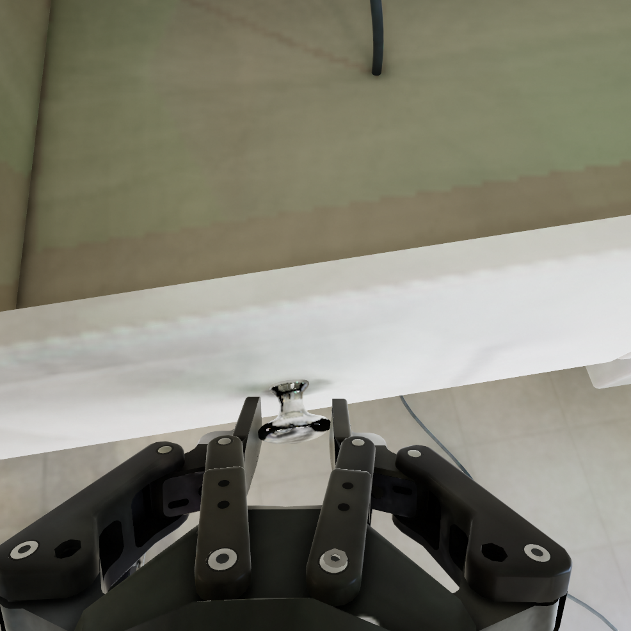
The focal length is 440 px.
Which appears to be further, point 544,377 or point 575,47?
point 544,377

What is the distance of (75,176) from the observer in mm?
299

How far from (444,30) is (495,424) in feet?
2.700

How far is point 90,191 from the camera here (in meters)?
0.294

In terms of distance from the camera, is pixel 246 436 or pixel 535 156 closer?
pixel 246 436

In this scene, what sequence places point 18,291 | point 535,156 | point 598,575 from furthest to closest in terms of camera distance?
point 598,575 > point 535,156 > point 18,291

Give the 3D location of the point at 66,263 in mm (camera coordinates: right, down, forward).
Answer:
(-154, -32, 273)

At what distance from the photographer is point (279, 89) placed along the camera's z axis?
0.323 m

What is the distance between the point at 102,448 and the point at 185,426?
845 millimetres

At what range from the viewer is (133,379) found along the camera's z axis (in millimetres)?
157

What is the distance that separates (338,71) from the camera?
1.074ft

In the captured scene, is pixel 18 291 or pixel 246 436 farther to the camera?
pixel 18 291

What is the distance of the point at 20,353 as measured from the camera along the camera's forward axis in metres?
0.123

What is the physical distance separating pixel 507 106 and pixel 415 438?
769 mm

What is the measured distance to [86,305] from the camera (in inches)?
4.93

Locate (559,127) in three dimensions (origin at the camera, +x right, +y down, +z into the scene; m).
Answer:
(0.165, -0.127, 0.299)

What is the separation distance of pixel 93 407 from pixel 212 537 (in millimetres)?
107

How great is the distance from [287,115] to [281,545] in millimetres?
285

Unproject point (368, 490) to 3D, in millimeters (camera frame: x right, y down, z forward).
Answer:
(14, 48, 120)

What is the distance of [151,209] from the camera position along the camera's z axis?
0.940ft

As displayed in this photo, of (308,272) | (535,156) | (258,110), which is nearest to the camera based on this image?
(308,272)

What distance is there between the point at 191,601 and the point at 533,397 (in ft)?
3.380

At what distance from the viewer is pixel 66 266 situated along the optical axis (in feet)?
0.894
